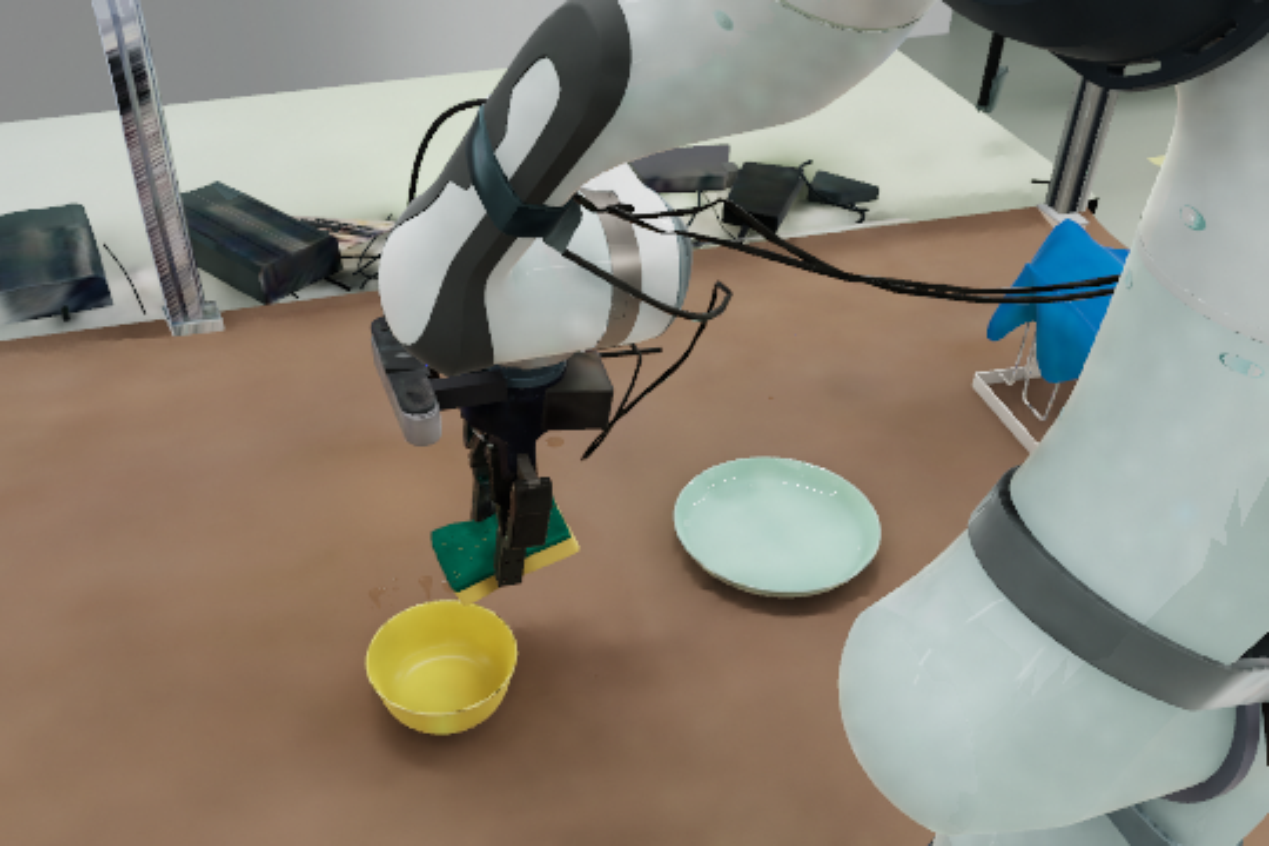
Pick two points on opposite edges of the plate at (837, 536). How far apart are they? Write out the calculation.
Physical span ~ 18.5 cm
Edges: (675, 527), (881, 527)
Apparent span = 881 - 675 = 206 px
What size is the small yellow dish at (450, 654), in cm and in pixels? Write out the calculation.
Physical span ~ 11.9 cm
Edges: (392, 714), (493, 613)
Apparent span = sqrt((493 - 392)**2 + (714 - 613)**2) = 143 px
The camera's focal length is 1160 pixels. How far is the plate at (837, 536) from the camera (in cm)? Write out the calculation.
Distance from the camera = focal length * physical span / apparent span = 1160 * 18.5 / 206 = 104.2 cm
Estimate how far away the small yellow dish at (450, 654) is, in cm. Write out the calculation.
Distance from the camera = focal length * physical span / apparent span = 1160 * 11.9 / 143 = 96.5 cm
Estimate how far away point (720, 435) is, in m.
1.20
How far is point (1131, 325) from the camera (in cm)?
38.1
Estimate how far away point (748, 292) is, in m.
1.43
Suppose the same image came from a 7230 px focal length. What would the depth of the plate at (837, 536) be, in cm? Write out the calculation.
Distance from the camera = focal length * physical span / apparent span = 7230 * 18.5 / 206 = 649.3 cm
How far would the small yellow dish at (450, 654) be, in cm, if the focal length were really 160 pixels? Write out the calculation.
Distance from the camera = focal length * physical span / apparent span = 160 * 11.9 / 143 = 13.3 cm
